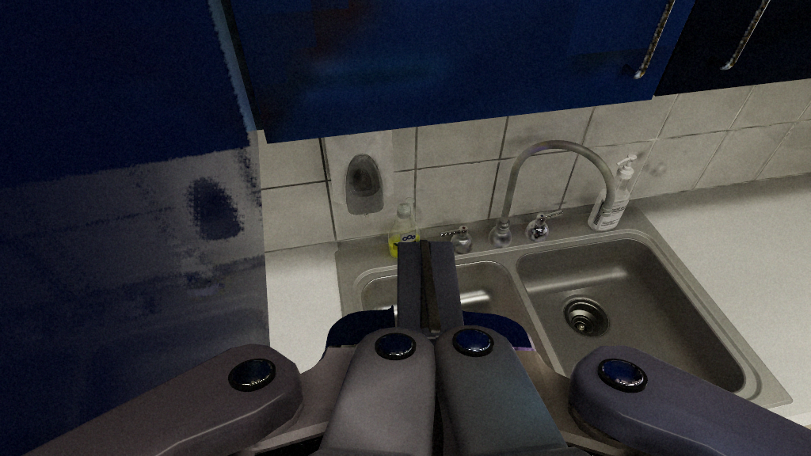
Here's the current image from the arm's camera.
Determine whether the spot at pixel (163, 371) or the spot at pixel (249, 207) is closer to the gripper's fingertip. the spot at pixel (163, 371)
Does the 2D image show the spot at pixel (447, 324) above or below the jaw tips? below
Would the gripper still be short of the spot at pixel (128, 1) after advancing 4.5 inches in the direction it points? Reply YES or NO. NO
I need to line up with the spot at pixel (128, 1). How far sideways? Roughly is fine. left by 4 inches
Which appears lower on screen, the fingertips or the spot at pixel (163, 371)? the spot at pixel (163, 371)
